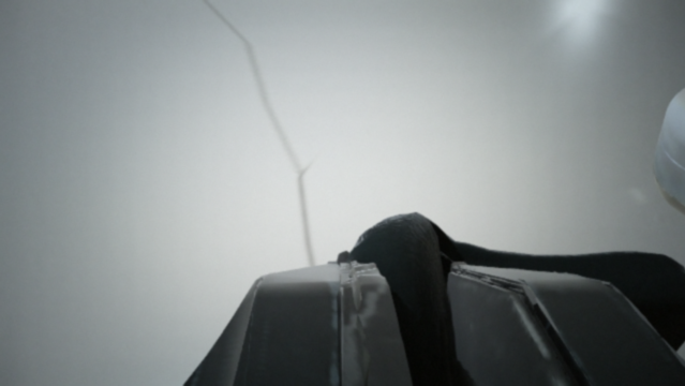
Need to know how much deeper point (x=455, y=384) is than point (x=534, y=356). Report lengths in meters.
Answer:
0.035
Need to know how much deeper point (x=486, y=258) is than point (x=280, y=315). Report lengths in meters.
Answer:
0.051
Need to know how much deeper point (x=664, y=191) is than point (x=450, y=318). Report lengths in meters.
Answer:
0.051
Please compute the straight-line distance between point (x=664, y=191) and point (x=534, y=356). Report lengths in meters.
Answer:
0.100
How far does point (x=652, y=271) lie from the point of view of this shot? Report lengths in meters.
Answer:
0.094
